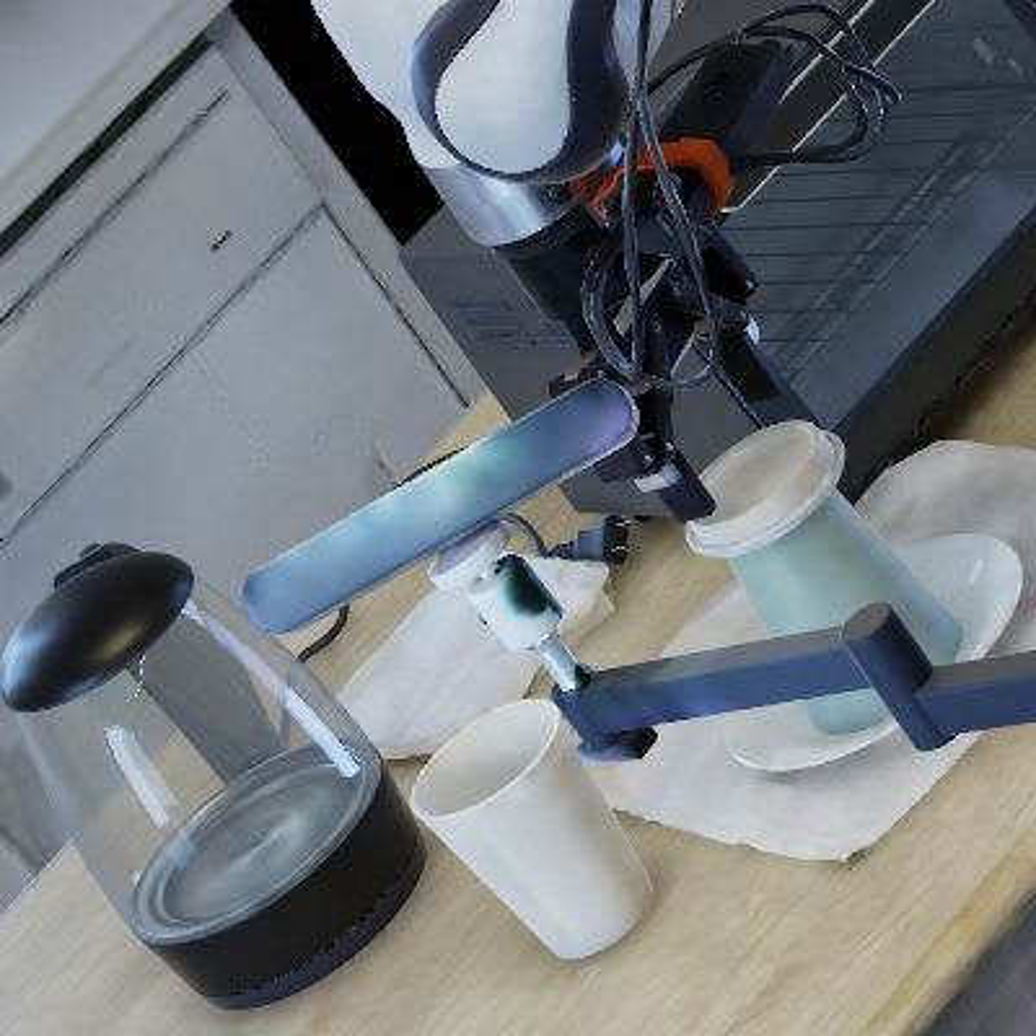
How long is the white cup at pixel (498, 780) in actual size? ~0.13 m
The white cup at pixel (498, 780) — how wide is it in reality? ~0.07 m
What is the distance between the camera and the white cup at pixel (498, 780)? ~3.06 m
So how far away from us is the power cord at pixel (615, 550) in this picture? ~3.36 m
